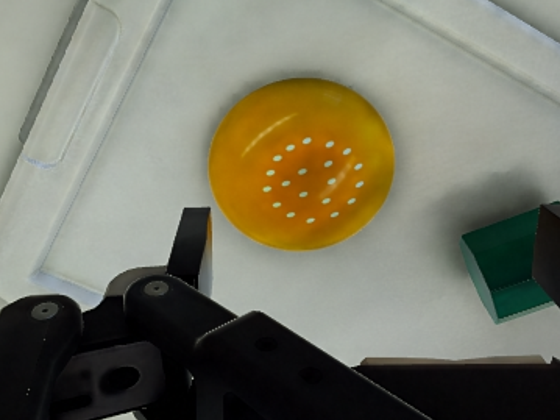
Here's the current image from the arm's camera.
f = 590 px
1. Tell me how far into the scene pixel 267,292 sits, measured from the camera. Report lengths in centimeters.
~26.0cm
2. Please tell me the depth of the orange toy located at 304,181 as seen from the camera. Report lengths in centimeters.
~21.4cm
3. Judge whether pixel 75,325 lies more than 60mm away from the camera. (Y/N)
Y
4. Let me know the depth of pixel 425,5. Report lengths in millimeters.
~200mm
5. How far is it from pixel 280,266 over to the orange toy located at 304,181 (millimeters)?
~53mm
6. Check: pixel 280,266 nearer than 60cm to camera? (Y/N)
Y
